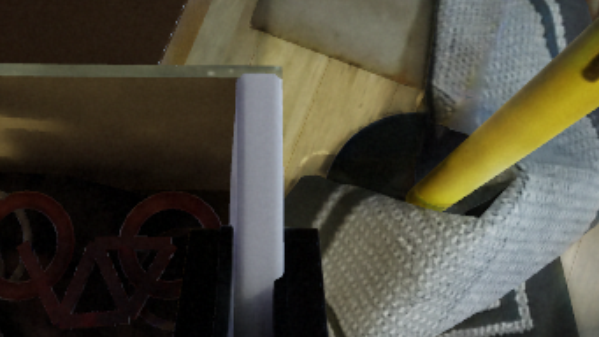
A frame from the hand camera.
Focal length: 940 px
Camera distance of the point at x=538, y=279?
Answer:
1.72 meters
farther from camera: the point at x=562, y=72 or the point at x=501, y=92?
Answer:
the point at x=501, y=92
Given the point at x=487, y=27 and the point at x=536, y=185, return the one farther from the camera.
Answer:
the point at x=487, y=27
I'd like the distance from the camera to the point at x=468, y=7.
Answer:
1.74 meters
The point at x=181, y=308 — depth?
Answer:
0.13 meters
